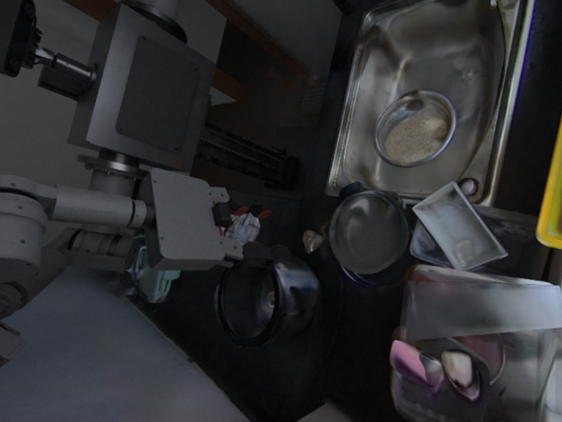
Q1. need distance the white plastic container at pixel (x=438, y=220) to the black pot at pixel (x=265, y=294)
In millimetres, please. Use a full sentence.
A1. The straight-line distance between the white plastic container at pixel (x=438, y=220) and the black pot at pixel (x=265, y=294) is 493 millimetres.

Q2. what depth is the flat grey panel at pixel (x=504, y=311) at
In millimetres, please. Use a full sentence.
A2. From the viewpoint of this photo, the flat grey panel at pixel (x=504, y=311) is 339 millimetres away.

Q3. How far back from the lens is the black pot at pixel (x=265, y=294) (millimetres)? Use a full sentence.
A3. The photo places the black pot at pixel (x=265, y=294) at a depth of 808 millimetres.

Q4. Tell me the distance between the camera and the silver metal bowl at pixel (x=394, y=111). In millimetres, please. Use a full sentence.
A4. By my estimate, the silver metal bowl at pixel (x=394, y=111) is 820 millimetres from the camera.

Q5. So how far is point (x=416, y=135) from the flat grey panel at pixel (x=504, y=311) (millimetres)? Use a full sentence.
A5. The distance of point (x=416, y=135) from the flat grey panel at pixel (x=504, y=311) is about 582 millimetres.

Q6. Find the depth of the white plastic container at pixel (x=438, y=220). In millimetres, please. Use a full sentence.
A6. The range from the camera to the white plastic container at pixel (x=438, y=220) is 544 millimetres.

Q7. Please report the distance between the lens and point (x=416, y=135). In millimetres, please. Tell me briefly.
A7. The camera's distance to point (x=416, y=135) comes out to 790 millimetres.

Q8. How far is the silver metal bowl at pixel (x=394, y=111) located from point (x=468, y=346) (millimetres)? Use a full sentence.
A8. Between the silver metal bowl at pixel (x=394, y=111) and point (x=468, y=346), the distance is 659 millimetres.

